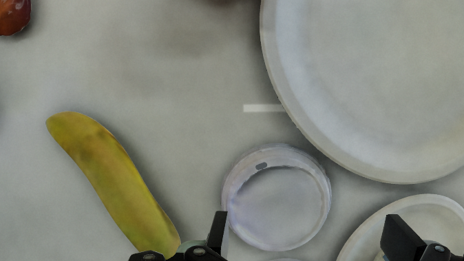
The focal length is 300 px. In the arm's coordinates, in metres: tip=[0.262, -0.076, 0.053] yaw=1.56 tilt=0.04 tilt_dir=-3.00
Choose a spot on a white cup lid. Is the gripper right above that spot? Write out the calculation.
White cup lid: pixel (276, 204)
Spot straight below the gripper: (294, 190)
Gap right in the image ≈ -0.013 m
Gap up in the image ≈ -0.011 m
Image right, in the arm's axes = (cos(yaw), sin(yaw)) = (cos(1.56), sin(1.56)) = (0.011, 1.000)
Image up, in the arm's axes = (-sin(yaw), cos(yaw)) = (-1.000, 0.011)
Move = gap right × image right + gap up × image up = -0.013 × (0.011, 1.000) + (-0.011) × (-1.000, 0.011) = (0.011, -0.013) m
Target = tip + move = (0.262, -0.076) + (0.011, -0.013) = (0.273, -0.089) m
Distance to move = √(0.011² + (-0.013)²) = 0.017 m
Lined up (within 0.02 m)? 0.017 < 0.02, so yes
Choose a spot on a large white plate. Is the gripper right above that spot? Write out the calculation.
Large white plate: pixel (399, 37)
Spot straight below the gripper: (294, 190)
Gap right in the image ≈ 0.078 m
Gap up in the image ≈ 0.122 m
Image right, in the arm's axes = (cos(yaw), sin(yaw)) = (cos(1.56), sin(1.56)) = (0.011, 1.000)
Image up, in the arm's axes = (-sin(yaw), cos(yaw)) = (-1.000, 0.011)
Move = gap right × image right + gap up × image up = 0.078 × (0.011, 1.000) + 0.122 × (-1.000, 0.011) = (-0.121, 0.079) m
Target = tip + move = (0.262, -0.076) + (-0.121, 0.079) = (0.141, 0.003) m
Distance to move = √((-0.121)² + 0.079²) = 0.145 m
Lined up (within 0.02 m)? 0.145 ≥ 0.02, so no
